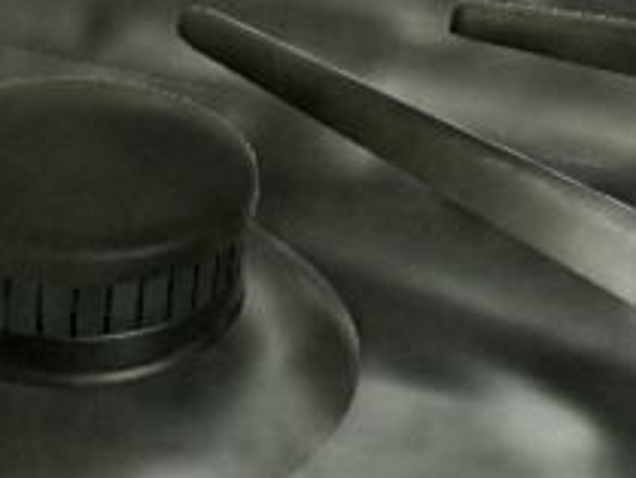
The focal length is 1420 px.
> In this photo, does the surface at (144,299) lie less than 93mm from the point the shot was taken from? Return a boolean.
False
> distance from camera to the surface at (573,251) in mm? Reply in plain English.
About 166mm.
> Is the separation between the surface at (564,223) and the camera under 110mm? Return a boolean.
False
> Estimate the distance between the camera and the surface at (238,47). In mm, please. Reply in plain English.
It's roughly 194mm from the lens.
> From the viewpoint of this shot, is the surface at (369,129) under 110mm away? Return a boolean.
False
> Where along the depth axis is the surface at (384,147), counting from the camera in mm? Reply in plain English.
It's roughly 181mm from the lens.
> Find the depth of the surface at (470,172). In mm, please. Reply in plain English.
Looks like 173mm.
